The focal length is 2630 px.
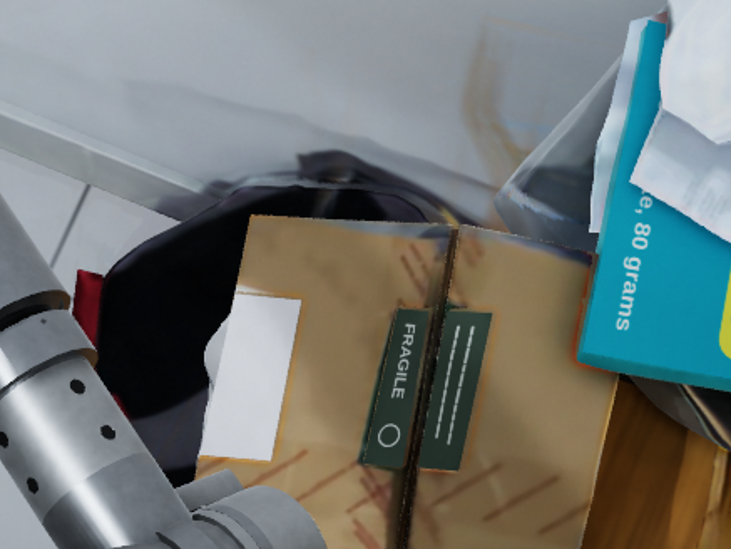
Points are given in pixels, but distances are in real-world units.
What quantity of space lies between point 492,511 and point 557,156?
0.257 m

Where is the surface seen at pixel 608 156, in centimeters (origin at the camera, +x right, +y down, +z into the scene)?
(15.1, -7.3, 163.5)

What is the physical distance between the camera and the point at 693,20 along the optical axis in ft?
5.387

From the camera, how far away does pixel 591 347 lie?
1.559m

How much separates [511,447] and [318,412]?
0.376 ft

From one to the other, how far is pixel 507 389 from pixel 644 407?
0.162m

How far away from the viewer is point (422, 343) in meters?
1.553

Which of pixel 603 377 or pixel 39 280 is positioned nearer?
pixel 39 280

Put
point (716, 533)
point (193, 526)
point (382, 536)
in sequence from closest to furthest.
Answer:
point (193, 526), point (382, 536), point (716, 533)

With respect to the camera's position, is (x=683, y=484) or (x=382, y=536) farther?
(x=683, y=484)

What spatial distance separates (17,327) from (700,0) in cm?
75.1

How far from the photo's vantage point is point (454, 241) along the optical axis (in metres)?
1.585

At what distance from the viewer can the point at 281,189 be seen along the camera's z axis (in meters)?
2.314

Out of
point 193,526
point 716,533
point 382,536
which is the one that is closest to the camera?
point 193,526

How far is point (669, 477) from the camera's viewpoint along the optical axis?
65.65 inches

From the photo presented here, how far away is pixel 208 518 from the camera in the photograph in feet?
3.323

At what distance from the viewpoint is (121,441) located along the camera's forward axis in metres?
1.010

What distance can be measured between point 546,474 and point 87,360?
0.558m

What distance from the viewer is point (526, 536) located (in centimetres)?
152.7

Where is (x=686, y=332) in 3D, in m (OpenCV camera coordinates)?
(0.191, 0.034, 1.568)

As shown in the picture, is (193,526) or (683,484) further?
(683,484)

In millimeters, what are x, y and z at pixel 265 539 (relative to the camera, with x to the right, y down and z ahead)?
(-39, 102, 1010)

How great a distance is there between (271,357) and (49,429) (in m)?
0.560
